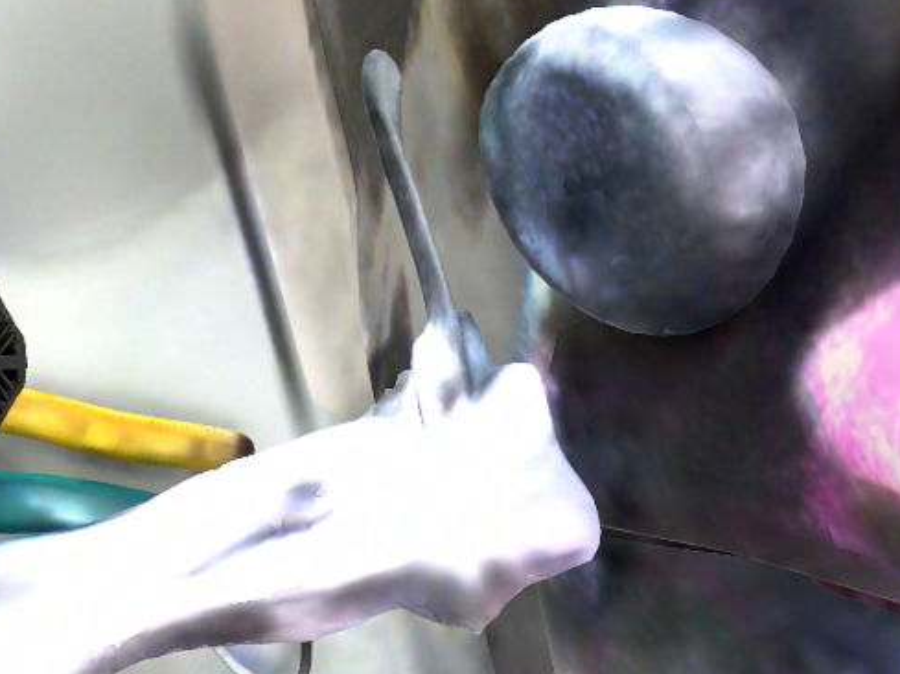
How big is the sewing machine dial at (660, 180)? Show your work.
Actual size: about 5.3 cm
Endpoints: (524, 44), (765, 285)
Size in pixels = sqrt((765 - 524)^2 + (285 - 44)^2) = 341 px
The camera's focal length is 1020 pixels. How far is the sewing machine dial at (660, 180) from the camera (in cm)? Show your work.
Depth = focal length * actual size / size in pixels = 1020 * 5.3 / 341 = 15.9 cm
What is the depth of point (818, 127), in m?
0.139
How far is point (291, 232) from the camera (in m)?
0.267
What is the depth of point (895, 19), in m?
0.127
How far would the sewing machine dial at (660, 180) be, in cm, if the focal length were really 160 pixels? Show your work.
Depth = focal length * actual size / size in pixels = 160 * 5.3 / 341 = 2.5 cm
